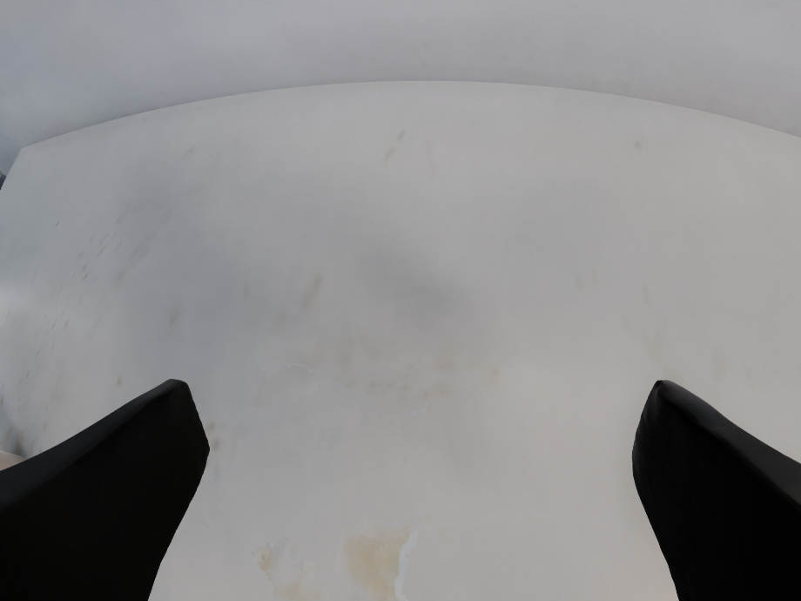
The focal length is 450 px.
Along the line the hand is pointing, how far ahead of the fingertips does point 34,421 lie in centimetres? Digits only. 7.7
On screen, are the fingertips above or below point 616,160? below
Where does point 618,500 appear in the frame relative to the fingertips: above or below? below
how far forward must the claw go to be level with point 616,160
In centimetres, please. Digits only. 12.2
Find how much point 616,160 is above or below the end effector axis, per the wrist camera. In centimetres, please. 4.6 up
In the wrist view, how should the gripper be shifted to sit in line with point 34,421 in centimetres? 25.3 left, 8.1 down
